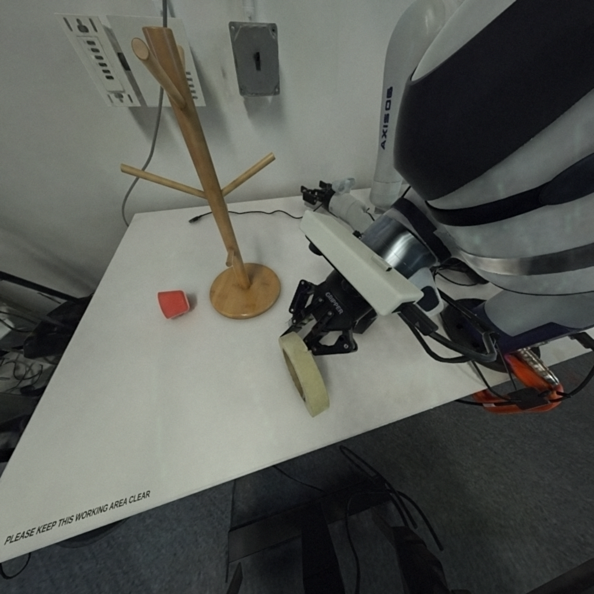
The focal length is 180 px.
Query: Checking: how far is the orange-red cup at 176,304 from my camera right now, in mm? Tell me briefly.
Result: About 351mm.
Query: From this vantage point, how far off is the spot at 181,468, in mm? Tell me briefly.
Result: 242mm or so.
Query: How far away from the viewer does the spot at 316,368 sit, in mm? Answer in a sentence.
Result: That's 212mm.
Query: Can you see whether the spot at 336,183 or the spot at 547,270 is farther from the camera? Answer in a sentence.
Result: The spot at 336,183 is deeper.
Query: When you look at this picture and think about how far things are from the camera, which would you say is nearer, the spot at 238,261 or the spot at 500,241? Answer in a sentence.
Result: The spot at 500,241 is closer to the camera.
